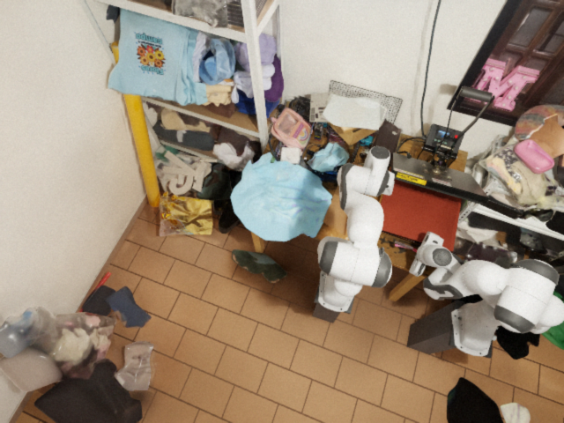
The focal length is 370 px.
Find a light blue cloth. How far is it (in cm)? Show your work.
Location: (302, 203)
Opposite edges: (259, 194), (321, 219)
Size in the image = √((321 − 259)² + (219 − 194)²) = 67 px
Physical size ≈ 34.4 cm
Distance = focal length × physical size ÷ size in the image = 370 × 34.4 ÷ 67 = 190.0 cm
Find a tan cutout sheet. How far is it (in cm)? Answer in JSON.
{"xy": [554, 139], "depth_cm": 159.0}
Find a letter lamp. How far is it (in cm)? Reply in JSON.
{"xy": [498, 69], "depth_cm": 159.8}
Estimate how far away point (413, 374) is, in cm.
224.2
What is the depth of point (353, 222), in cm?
109.6
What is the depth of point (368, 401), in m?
2.185
